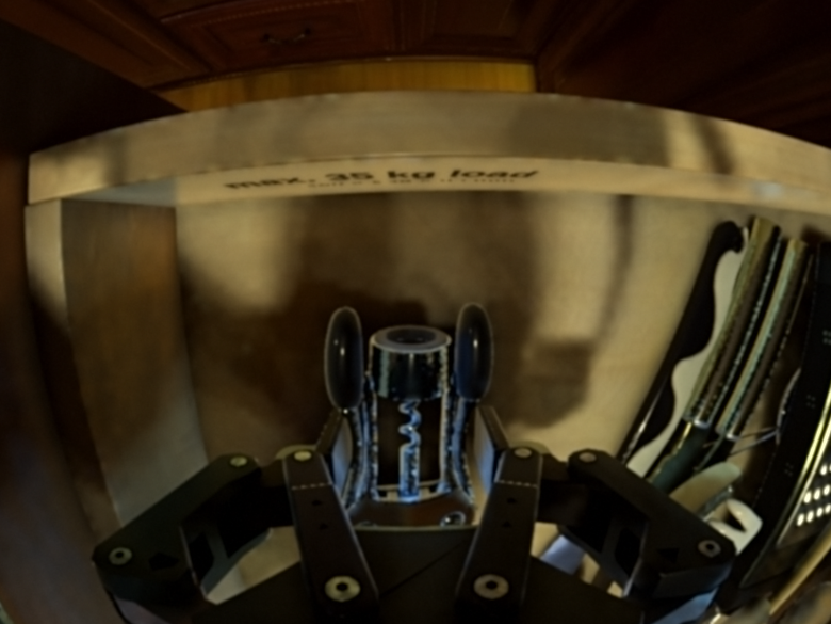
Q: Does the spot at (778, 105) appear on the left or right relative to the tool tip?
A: right
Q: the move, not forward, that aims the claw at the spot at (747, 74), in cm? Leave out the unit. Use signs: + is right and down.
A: (+27.2, -21.8)
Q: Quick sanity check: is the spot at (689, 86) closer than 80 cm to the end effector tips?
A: Yes
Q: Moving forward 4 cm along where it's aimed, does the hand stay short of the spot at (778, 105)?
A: Yes
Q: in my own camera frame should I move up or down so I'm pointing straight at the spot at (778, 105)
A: up
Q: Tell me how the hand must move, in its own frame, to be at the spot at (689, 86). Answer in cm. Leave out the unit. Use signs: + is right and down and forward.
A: (+27.6, -23.2, +18.6)
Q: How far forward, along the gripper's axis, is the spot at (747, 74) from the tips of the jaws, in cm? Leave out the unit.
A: 9.7
